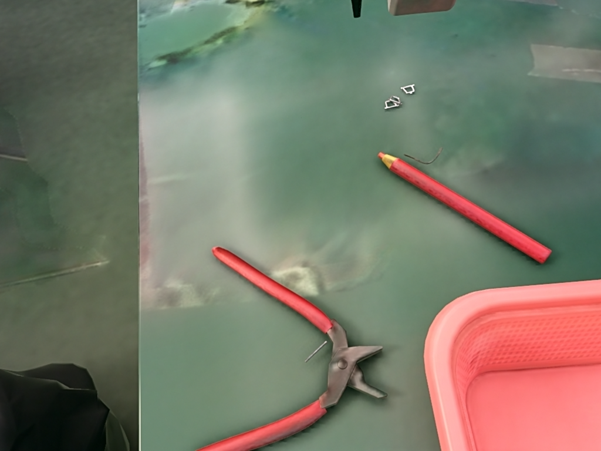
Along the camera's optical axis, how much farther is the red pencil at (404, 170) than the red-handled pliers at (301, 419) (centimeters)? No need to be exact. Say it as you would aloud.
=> seven centimetres
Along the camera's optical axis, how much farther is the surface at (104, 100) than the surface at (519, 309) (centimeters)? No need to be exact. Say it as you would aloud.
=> one hundred eighteen centimetres
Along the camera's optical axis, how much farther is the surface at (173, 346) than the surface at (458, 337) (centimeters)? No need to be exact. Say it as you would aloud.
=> seven centimetres
